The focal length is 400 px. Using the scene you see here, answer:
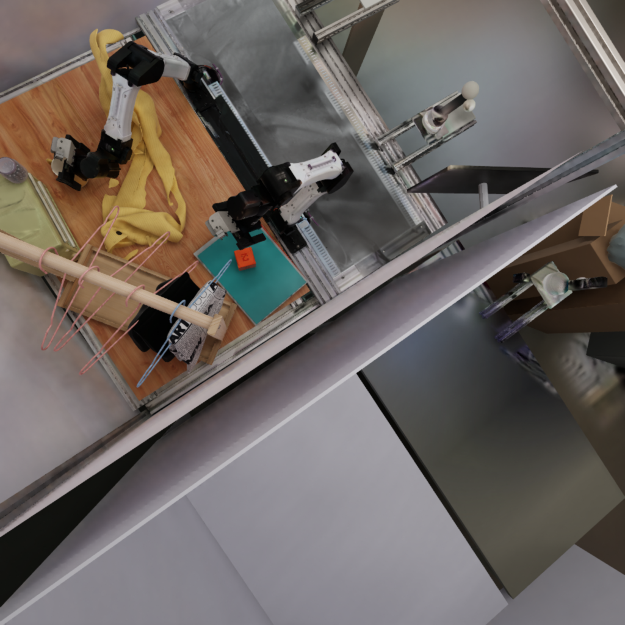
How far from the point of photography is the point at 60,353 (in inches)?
46.38

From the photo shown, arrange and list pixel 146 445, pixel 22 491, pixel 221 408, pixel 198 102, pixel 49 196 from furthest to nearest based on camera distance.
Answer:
pixel 146 445 → pixel 198 102 → pixel 49 196 → pixel 221 408 → pixel 22 491

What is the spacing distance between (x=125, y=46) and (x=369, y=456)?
1.483m

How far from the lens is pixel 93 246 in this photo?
54.38 inches

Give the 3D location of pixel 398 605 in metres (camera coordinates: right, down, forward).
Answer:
(0.310, 1.052, 1.453)

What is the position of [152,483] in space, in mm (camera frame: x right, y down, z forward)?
(-272, 291, 688)

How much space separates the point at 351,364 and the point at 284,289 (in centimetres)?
88.6

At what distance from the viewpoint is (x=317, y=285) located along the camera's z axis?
4.897 ft

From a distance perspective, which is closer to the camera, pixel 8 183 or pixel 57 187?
pixel 8 183

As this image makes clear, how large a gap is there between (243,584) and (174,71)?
1671 millimetres

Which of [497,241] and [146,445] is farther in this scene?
[146,445]

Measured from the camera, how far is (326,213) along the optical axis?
4.967 feet

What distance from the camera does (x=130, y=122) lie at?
1189mm

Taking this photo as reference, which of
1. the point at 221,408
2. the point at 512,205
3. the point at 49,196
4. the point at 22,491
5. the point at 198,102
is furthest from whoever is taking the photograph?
the point at 198,102

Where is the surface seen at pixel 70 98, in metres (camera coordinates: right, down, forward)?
(-0.841, -0.744, 1.405)

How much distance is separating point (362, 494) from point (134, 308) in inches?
40.95

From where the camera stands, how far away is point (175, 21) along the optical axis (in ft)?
4.852

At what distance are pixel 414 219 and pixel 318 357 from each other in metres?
0.917

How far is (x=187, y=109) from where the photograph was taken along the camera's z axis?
1.466 metres

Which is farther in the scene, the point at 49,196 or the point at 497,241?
the point at 49,196

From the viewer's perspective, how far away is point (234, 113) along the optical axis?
1488 millimetres

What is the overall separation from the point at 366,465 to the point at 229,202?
3.418ft

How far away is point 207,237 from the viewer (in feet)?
4.735
